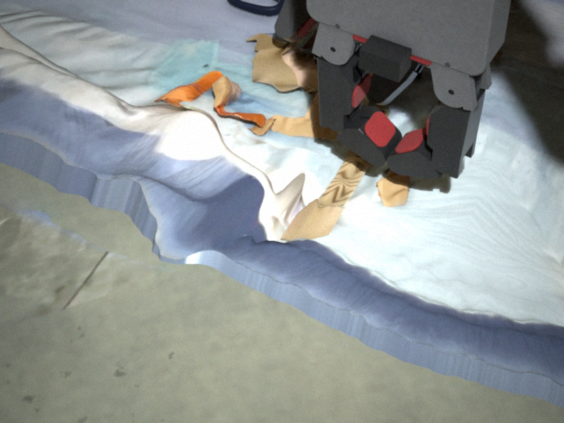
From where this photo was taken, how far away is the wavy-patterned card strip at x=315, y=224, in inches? 43.5in
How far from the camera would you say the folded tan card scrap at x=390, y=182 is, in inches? 44.5in
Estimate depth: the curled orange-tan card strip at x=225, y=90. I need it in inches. 46.6in
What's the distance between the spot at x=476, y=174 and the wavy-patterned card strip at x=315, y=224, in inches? 7.3in
